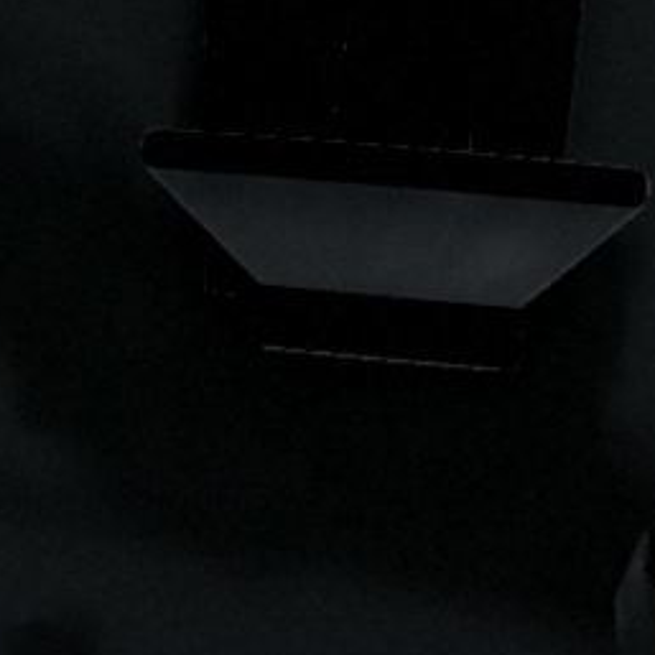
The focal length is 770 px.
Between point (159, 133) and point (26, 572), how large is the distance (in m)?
0.20

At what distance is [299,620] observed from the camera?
21.9 centimetres

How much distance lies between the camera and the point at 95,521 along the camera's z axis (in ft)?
0.70

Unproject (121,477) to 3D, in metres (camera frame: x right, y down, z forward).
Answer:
(-0.056, 0.042, 0.203)

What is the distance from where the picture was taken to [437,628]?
0.703 feet

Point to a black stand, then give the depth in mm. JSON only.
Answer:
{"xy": [345, 174], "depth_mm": 79}

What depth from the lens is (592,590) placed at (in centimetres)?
20.1

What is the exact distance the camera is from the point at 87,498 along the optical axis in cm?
20.8

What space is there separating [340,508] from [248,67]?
0.370ft

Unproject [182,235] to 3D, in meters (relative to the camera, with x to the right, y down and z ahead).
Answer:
(-0.032, -0.020, 0.168)

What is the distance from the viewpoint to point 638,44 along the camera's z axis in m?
0.14

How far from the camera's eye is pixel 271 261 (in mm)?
132

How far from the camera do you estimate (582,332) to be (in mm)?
166
